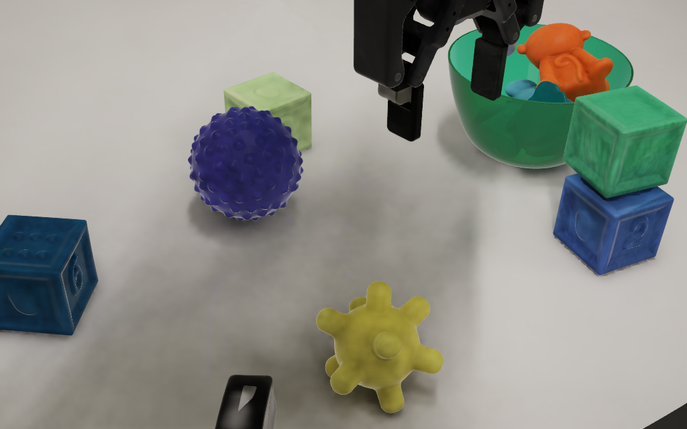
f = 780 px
Tell me the distance from the camera to the yellow spiky toy seen at [396, 349]. Reply in plain English. Answer: The yellow spiky toy seen at [396, 349] sits about 16.5 in away.
Distance of the green cube seen at [616, 131] from the lens? Reply in plain English. Answer: 20.3 in from the camera.
distance camera point [490, 389]
Reply in plain English. Answer: About 18.7 in.
whether point [531, 259] is farther from the viewer than point [333, 377]
Return a boolean. Answer: True
What's the camera's distance to the purple ball seen at [253, 184]? Reply in plain English. Answer: Roughly 21.9 in from the viewpoint.
State how much farther from the camera point [370, 195] is than point [270, 427]. Reply in plain English. Answer: Just about 14.0 in.
